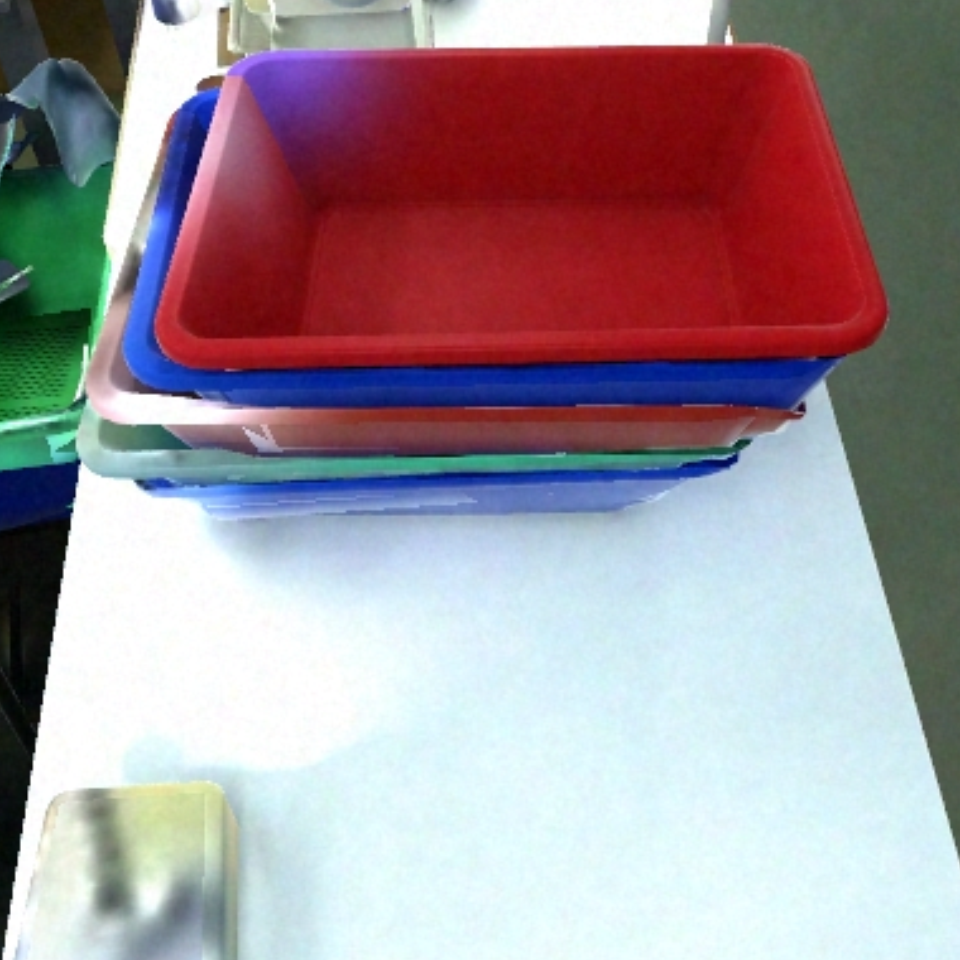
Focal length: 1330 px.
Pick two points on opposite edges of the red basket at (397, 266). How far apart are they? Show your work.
Actual size ≈ 41.1 cm
Opposite edges: (184, 212), (853, 199)
Apparent size = sqrt((853 - 184)^2 + (212 - 199)^2) = 669 px
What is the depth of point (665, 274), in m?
0.932
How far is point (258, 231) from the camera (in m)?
0.884
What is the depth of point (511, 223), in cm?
97.8
